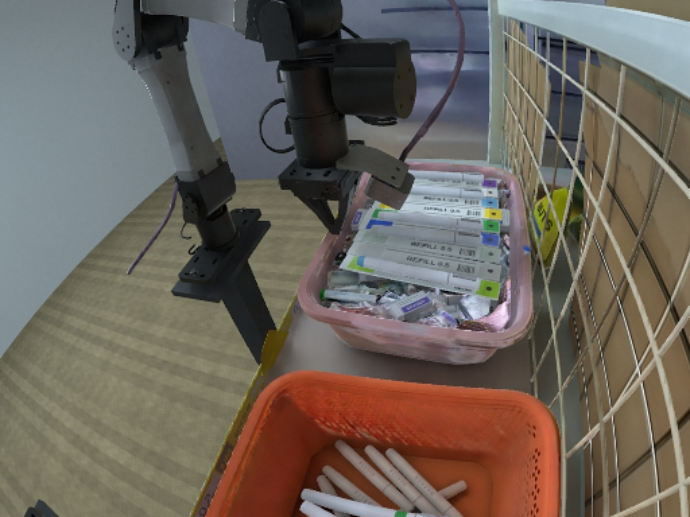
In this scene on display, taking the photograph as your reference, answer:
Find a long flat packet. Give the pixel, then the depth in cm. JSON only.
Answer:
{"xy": [435, 208], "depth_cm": 48.8}

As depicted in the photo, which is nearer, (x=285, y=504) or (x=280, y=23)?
(x=280, y=23)

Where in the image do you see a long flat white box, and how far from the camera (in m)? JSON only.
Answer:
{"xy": [468, 249], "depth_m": 0.411}

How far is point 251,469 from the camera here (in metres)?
0.250

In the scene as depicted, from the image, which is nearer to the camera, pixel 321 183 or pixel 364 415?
pixel 364 415

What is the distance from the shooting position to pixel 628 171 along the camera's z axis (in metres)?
0.197

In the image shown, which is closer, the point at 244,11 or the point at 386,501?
the point at 244,11

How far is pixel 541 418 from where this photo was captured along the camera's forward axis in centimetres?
23.5

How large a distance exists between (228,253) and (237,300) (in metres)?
0.128

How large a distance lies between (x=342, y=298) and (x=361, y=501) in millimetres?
215

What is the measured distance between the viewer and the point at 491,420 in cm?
26.6

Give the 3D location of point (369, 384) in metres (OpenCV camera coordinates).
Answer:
(0.021, 0.106, 0.288)

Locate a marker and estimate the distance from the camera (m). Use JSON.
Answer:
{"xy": [399, 497], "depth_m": 0.270}

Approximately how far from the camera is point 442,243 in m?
0.428

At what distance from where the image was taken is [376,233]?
452 mm

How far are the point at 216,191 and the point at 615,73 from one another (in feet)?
1.660

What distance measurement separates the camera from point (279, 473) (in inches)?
11.15

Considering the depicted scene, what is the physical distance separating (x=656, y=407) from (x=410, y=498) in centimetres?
21.9

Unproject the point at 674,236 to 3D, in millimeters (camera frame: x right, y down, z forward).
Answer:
(183, -12, 140)

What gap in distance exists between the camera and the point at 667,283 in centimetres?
14.9
